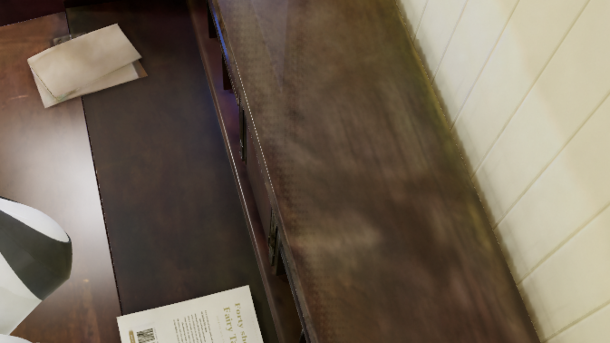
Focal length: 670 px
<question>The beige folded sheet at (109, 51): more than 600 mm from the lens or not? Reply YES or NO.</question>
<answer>YES</answer>
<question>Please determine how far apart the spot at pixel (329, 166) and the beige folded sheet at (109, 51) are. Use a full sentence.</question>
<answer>The straight-line distance between the spot at pixel (329, 166) and the beige folded sheet at (109, 51) is 565 mm.</answer>
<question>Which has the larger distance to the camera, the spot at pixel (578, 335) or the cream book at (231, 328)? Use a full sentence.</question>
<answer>Depth comparison of the spot at pixel (578, 335) and the cream book at (231, 328): the farther is the cream book at (231, 328).</answer>
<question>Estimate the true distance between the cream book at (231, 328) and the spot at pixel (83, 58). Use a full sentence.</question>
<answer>As the crow flies, the cream book at (231, 328) to the spot at pixel (83, 58) is 570 mm.</answer>
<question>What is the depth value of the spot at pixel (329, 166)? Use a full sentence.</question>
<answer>In this image, the depth of the spot at pixel (329, 166) is roughly 890 mm.</answer>
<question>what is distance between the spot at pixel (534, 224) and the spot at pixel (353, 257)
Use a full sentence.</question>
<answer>The distance from the spot at pixel (534, 224) to the spot at pixel (353, 257) is 229 mm.</answer>
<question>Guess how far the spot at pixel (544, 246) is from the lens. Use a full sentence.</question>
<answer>The range from the camera to the spot at pixel (544, 246) is 798 mm.</answer>
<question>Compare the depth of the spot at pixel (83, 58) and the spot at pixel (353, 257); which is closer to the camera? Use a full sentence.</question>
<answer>Between the spot at pixel (83, 58) and the spot at pixel (353, 257), the lens is nearest to the spot at pixel (353, 257).</answer>
